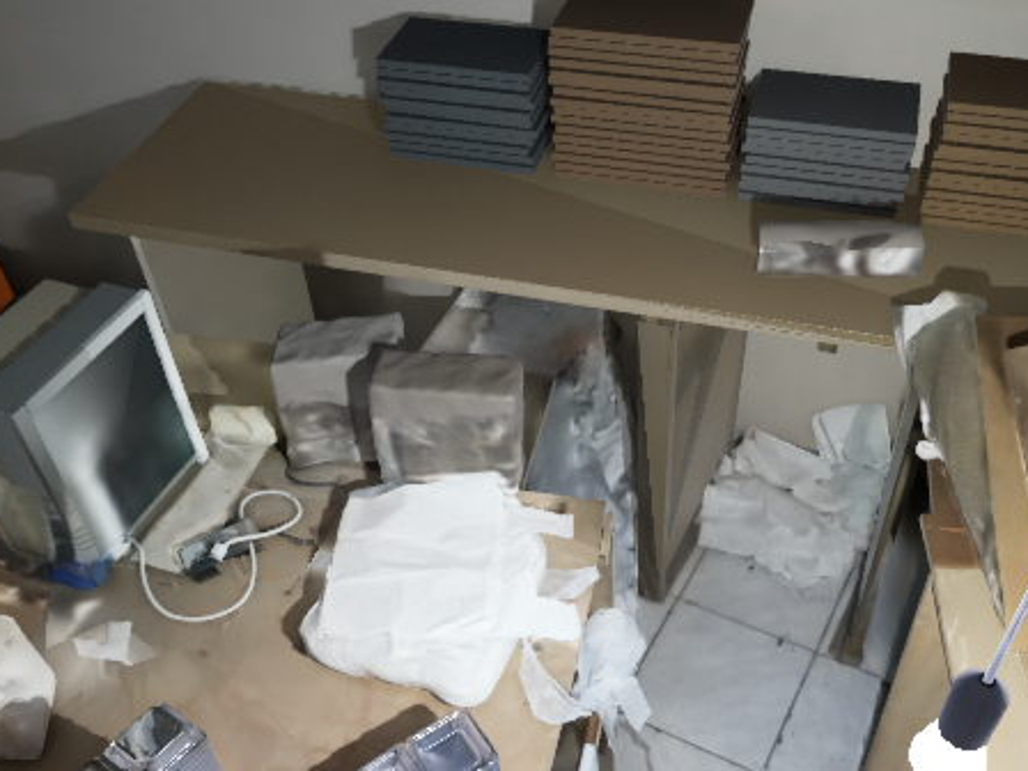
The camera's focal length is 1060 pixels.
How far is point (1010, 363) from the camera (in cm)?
199.9
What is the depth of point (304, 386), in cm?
201.6
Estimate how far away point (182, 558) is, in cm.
198.9
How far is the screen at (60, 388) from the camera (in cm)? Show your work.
Actual size ≈ 47.9 cm
Opposite edges: (12, 305), (142, 530)
Size in pixels = √((142 − 12)² + (530 − 305)²) = 260 px
Depth = focal length × actual size / size in pixels = 1060 × 47.9 / 260 = 195.3 cm
